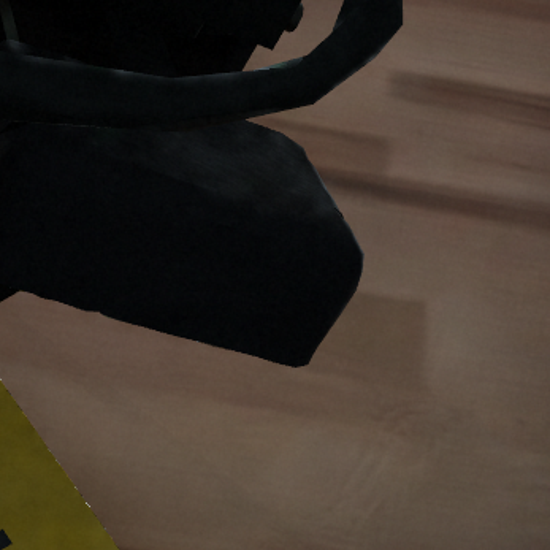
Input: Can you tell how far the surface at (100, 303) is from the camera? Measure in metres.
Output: 0.204m
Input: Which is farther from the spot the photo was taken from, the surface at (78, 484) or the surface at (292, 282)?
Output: the surface at (78, 484)
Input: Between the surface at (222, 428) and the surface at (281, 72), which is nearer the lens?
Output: the surface at (281, 72)
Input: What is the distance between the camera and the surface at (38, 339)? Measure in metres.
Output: 0.440m
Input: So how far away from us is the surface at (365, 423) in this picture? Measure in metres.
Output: 0.443m
